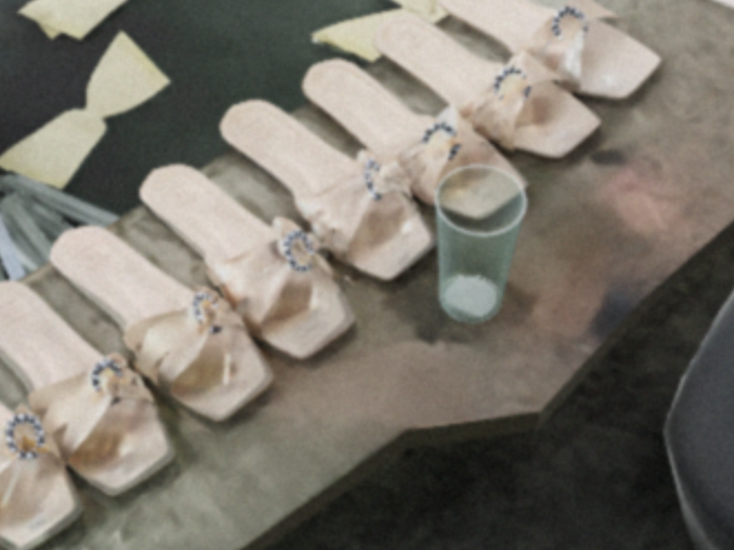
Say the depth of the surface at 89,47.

~10.7 feet

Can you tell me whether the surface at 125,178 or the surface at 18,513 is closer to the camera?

The surface at 18,513

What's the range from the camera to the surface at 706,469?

~9.0 feet

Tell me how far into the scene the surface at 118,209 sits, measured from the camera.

~10.2 feet

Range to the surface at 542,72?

~9.7 feet

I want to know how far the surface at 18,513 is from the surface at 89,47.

~2.4 feet

